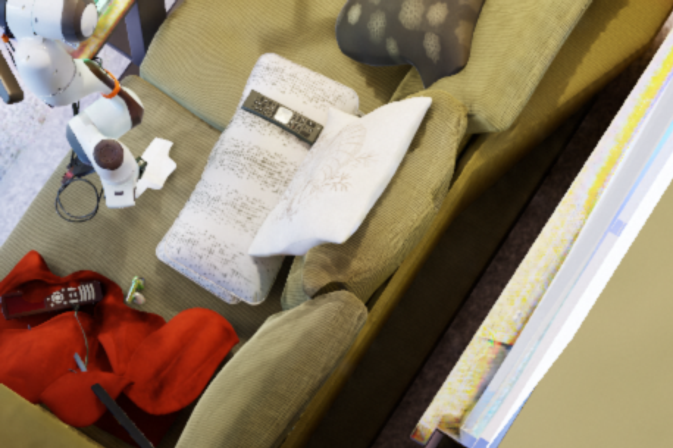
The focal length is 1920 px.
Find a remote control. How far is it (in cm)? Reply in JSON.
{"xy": [53, 300], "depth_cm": 444.0}
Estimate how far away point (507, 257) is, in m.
5.012
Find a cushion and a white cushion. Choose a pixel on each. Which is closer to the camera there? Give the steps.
Cushion: at (212, 438), depth: about 402.2 cm
White cushion: at (252, 152), depth: about 446.7 cm
Compare the depths: 402.2 < 446.7
Closer: cushion
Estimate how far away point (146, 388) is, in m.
4.314
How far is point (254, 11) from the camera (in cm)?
471.1
